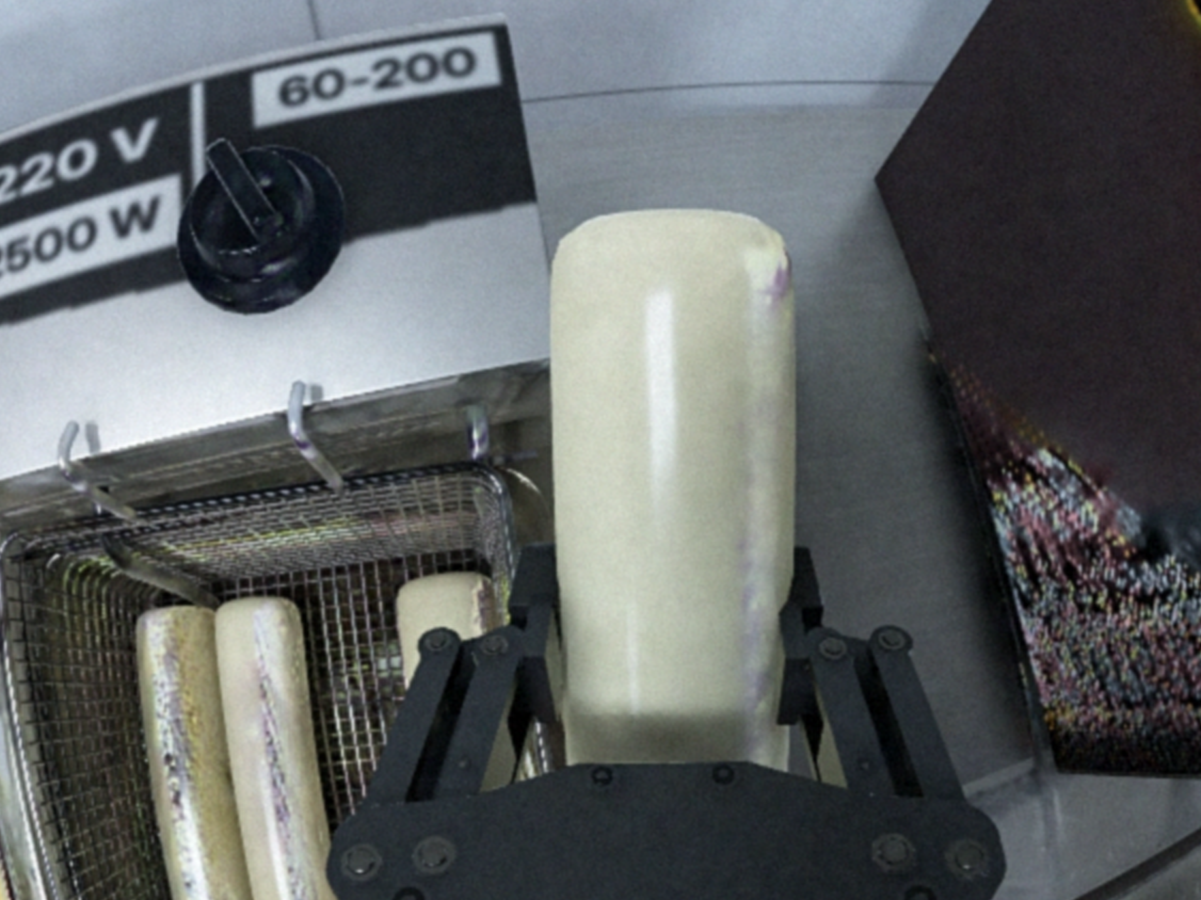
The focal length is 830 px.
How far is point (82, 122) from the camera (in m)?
0.212
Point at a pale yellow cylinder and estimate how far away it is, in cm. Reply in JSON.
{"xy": [698, 465], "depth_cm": 12.7}
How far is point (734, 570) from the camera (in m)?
0.131
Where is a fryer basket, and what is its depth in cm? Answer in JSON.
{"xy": [139, 515], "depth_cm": 24.0}
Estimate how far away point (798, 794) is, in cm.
10.5
